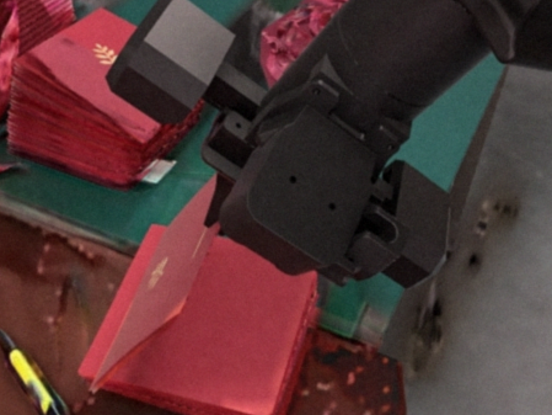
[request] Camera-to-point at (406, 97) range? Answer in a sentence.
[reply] The point at (406, 97) sits about 27.6 cm away.
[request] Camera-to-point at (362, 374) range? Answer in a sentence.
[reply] The point at (362, 374) sits about 53.4 cm away.
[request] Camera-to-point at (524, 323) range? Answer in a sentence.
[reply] The point at (524, 323) sits about 126.4 cm away.
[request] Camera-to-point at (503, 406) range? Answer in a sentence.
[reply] The point at (503, 406) sits about 112.5 cm away.
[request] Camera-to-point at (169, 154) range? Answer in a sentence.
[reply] The point at (169, 154) sits about 71.3 cm away.
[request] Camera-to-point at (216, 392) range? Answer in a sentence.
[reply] The point at (216, 392) sits about 46.0 cm away.
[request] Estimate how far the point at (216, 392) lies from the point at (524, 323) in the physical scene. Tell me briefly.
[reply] roughly 95.5 cm
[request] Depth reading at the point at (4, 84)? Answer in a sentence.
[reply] It's roughly 69.5 cm from the lens.
